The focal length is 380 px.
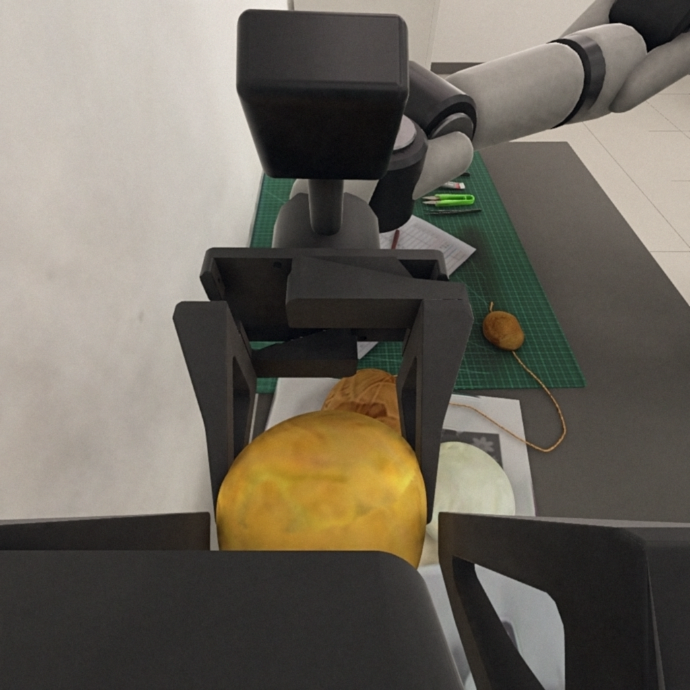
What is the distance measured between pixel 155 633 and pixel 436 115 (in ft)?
0.858

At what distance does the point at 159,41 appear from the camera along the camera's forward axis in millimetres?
330

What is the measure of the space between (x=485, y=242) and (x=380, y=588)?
665 millimetres

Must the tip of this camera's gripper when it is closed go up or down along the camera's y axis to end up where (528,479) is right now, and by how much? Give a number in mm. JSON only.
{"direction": "down", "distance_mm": 86}

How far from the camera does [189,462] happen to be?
39.0cm

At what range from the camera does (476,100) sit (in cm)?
25.2

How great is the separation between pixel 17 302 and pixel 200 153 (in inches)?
12.26

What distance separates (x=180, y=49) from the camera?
375mm

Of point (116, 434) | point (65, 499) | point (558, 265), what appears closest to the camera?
point (65, 499)

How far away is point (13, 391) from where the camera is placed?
181 millimetres

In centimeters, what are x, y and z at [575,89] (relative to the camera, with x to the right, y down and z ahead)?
(17.8, -19.7, 28.9)

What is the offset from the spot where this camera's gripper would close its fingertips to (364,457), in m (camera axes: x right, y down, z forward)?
(0.012, -0.023, 0.000)

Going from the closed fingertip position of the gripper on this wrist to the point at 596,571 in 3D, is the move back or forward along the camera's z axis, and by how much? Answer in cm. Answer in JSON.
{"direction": "back", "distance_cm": 6.6}

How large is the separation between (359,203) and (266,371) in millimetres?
96

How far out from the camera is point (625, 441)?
42.5 centimetres

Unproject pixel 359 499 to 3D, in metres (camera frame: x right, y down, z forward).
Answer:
(0.004, 0.038, 0.093)

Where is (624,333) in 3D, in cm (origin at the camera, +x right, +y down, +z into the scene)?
(38.6, -1.6, 51.8)

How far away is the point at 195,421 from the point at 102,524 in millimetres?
367

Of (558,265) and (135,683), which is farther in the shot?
(558,265)

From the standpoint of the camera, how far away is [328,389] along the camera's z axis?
0.456 meters

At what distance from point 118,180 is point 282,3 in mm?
1153

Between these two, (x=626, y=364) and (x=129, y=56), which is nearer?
(x=129, y=56)

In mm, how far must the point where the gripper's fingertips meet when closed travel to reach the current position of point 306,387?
348

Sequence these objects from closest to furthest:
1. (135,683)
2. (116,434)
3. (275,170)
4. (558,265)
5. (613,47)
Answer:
(135,683), (275,170), (116,434), (613,47), (558,265)

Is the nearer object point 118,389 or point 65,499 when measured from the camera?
point 65,499

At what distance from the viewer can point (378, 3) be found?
45.15 inches

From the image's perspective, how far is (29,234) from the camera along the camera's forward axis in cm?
19.1
